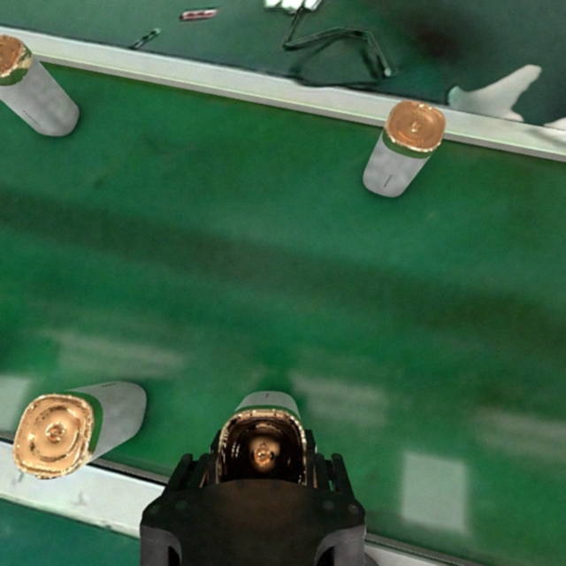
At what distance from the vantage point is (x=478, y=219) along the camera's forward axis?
294mm

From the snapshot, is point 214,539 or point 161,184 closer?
point 214,539

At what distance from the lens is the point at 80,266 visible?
11.10 inches

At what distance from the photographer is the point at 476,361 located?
25.9 centimetres

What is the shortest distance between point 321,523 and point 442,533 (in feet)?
0.691

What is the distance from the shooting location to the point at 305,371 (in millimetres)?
257

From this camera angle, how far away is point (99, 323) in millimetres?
268

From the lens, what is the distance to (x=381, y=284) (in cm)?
27.7

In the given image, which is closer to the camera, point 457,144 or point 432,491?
point 432,491

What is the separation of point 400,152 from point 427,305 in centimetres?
14.8

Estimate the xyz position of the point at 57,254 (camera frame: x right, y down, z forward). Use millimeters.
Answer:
(-239, -30, 285)

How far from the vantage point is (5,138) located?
320 mm

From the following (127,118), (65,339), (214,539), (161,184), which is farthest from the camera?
(127,118)

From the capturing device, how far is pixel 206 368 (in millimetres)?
258

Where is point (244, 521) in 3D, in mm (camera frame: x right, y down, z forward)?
(-15, 90, 102)

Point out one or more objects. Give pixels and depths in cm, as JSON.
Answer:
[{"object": "white canister", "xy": [77, 438], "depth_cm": 17.8}, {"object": "dark cable", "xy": [337, 30], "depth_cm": 34.5}]

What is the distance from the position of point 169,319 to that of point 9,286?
17.2 centimetres

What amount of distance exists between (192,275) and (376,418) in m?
0.226
